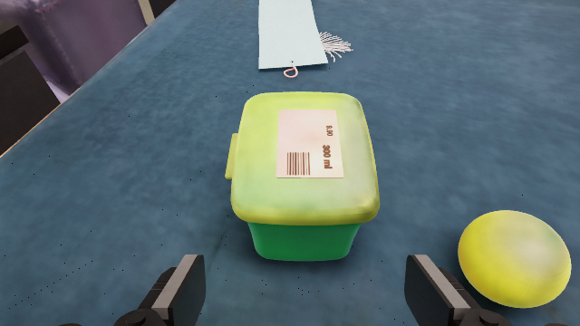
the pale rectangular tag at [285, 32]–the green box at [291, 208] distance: 289 millimeters
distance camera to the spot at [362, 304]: 188 millimeters
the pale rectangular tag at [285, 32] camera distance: 381 millimeters
